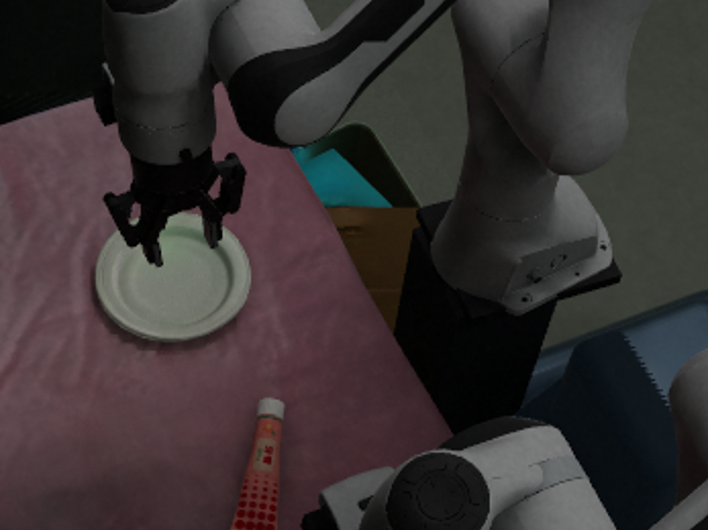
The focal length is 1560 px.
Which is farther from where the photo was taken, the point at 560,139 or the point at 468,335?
the point at 468,335

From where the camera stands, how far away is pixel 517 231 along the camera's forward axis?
178.2 cm

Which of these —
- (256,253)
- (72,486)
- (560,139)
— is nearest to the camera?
(560,139)

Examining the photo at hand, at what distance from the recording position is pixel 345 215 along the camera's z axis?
7.738ft

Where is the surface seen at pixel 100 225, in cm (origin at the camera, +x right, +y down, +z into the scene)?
(-30.3, -4.7, 190.0)

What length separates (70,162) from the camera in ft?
6.399

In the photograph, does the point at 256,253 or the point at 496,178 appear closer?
the point at 496,178

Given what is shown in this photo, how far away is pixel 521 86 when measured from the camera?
5.186ft

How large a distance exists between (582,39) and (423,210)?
0.449 metres

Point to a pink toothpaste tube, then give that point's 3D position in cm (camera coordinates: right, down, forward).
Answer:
(258, 502), at (-10.4, 25.8, 169.1)

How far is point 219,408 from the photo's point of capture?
1770 mm

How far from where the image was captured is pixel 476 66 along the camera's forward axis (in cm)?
164.3

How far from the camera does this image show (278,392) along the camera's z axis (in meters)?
1.788

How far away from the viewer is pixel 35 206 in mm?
1908

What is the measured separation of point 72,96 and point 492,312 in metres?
0.856

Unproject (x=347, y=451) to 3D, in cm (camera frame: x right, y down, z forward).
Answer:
(-0.7, 21.0, 175.1)

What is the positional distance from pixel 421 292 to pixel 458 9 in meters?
0.439

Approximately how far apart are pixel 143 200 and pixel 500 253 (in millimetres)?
491
